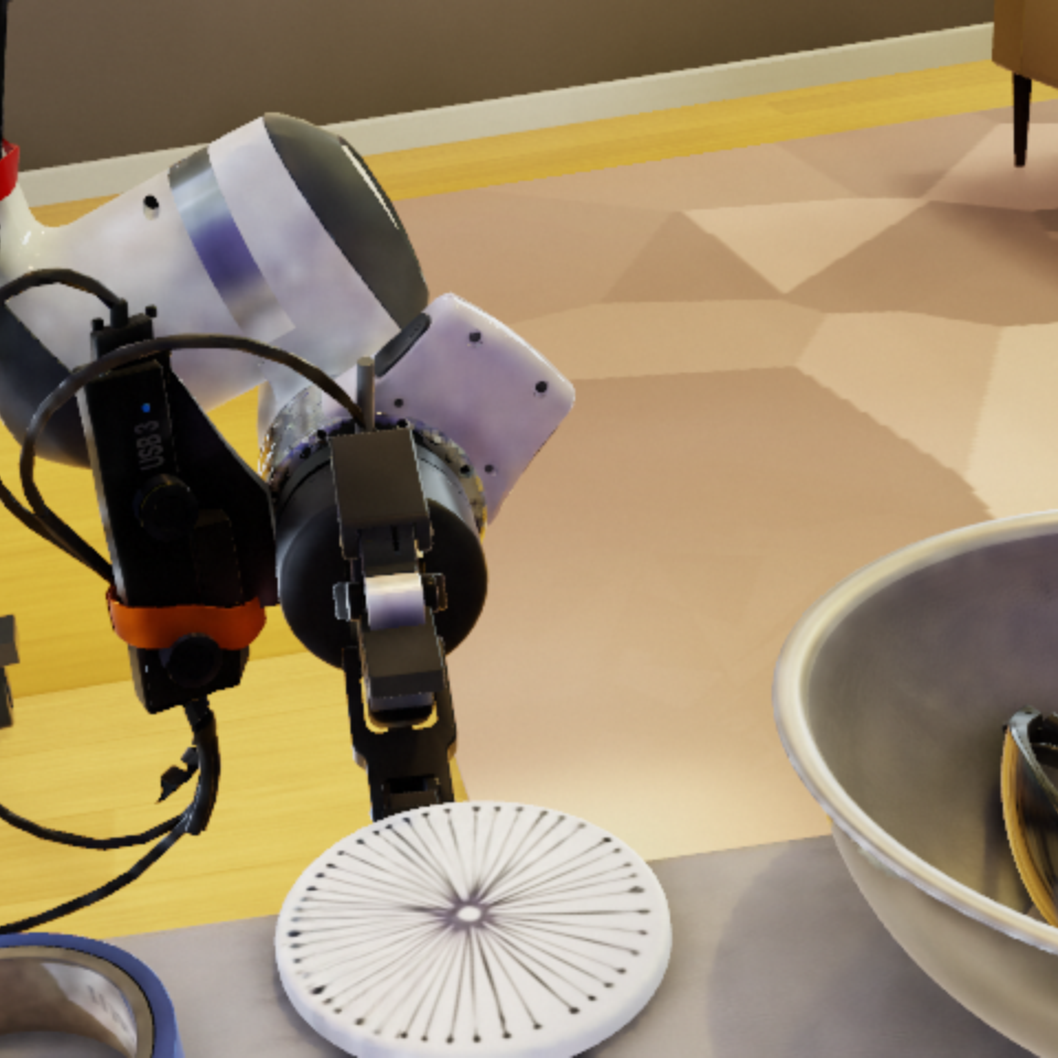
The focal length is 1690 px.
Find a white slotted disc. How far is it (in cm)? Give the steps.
Location: (488, 889)
Opposite edges: (275, 930), (670, 930)
Size in pixels = 670 − 275 = 395 px
Real size ≈ 10.3 cm
Depth = focal length × real size ÷ size in pixels = 1690 × 10.3 ÷ 395 = 44.1 cm
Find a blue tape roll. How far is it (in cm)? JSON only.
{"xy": [27, 970], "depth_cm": 43.2}
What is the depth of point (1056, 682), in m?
0.464
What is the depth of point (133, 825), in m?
1.829
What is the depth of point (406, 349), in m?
0.621
